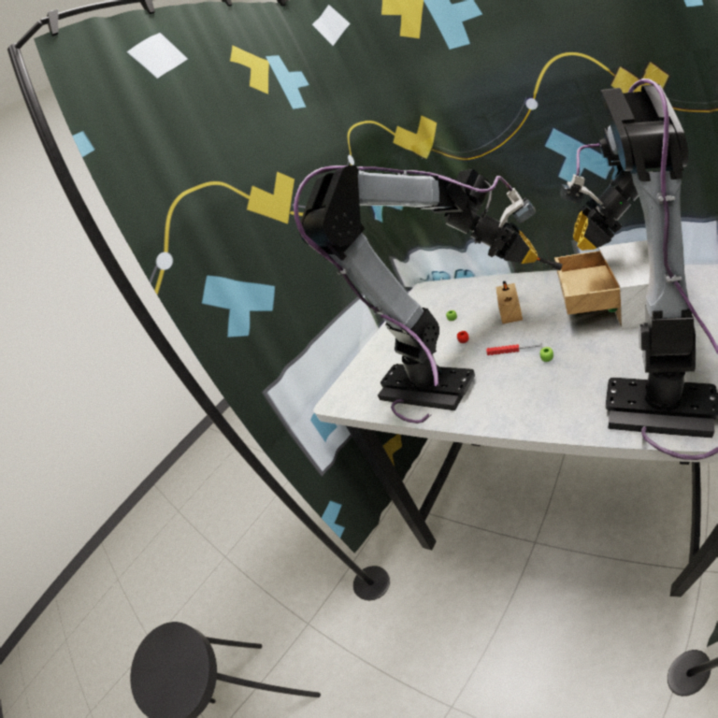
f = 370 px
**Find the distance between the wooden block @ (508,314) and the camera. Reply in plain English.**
Somewhere near 0.798 metres.

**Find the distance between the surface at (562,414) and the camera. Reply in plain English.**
Somewhere near 0.541 metres.

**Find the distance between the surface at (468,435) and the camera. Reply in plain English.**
Somewhere near 0.602 metres.

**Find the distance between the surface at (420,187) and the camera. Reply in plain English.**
Somewhere near 0.589 metres.

